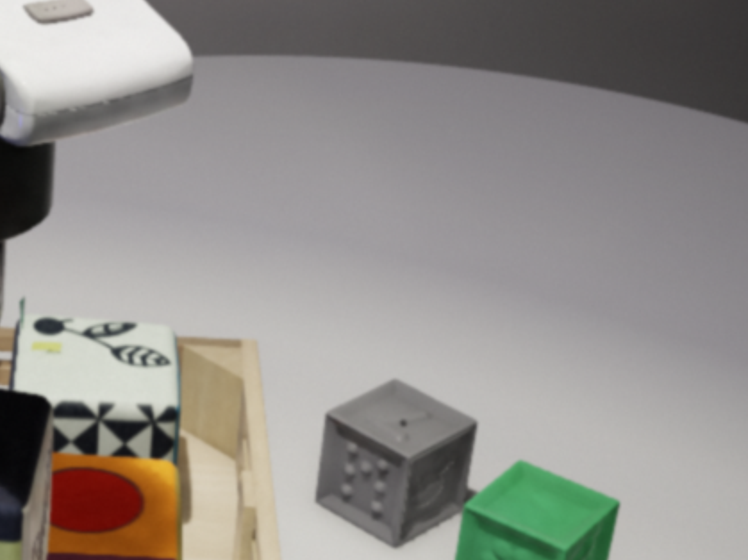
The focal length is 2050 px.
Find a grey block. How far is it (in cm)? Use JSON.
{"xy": [397, 453], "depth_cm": 97.5}
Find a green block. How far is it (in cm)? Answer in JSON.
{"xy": [522, 537], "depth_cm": 92.8}
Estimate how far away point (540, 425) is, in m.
1.111
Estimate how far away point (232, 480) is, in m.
1.032
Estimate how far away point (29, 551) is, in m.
0.711
